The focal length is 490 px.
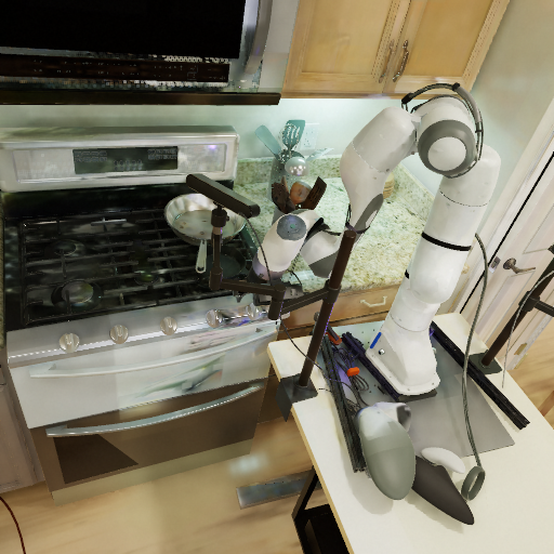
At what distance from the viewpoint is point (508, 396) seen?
1414 mm

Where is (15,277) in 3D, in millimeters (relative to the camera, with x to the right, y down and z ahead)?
(-735, 2, 1386)

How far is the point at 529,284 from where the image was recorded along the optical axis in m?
2.08

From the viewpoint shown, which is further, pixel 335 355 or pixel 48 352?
pixel 335 355

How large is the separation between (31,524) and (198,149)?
4.738 feet

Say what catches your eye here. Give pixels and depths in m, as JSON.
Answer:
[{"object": "stove grate", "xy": [80, 314], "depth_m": 1.313}, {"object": "oven door", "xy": [158, 363], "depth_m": 1.327}]

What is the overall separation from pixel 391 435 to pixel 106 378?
2.575 feet

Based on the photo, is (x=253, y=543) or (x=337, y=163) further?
(x=337, y=163)

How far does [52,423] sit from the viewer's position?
143.7 cm

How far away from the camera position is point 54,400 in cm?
136.6

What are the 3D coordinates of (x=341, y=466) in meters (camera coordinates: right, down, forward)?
(0.152, 0.449, 1.165)

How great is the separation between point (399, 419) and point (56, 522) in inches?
52.81

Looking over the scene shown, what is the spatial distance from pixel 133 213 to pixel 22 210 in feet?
1.11

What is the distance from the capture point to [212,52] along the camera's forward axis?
119.1 cm

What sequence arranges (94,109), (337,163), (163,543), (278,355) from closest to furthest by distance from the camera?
(278,355)
(94,109)
(163,543)
(337,163)

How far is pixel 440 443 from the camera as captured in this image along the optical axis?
1.25 m

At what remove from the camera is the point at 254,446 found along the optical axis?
6.965 feet

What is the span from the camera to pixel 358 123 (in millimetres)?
2009
